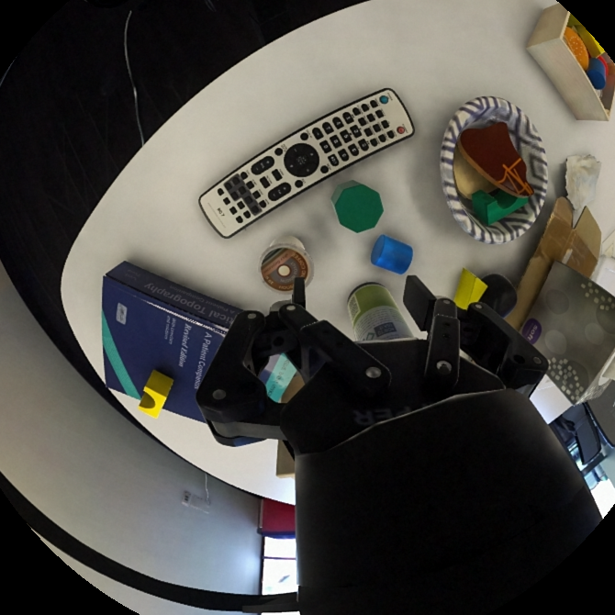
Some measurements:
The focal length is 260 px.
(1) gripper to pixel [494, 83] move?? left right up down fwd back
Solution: Right: 0.175 metres / up: 0.201 metres / forward: 0.088 metres
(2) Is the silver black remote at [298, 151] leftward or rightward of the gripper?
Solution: Left
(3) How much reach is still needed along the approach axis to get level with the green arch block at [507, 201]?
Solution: 0.062 metres
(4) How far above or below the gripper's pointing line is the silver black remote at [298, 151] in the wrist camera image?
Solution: Up: 0.091 metres
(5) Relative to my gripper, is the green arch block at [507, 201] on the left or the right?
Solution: Right
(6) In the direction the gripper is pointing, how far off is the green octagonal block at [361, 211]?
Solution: 0.048 metres
